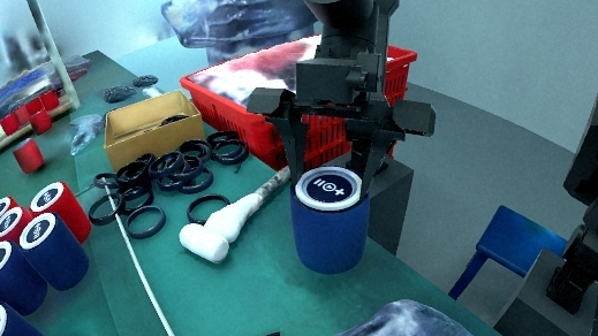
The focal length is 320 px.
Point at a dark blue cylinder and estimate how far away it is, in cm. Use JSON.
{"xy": [323, 247], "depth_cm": 33.1}
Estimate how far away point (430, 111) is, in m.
0.255
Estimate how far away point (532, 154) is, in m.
1.605
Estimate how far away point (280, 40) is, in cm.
196.1
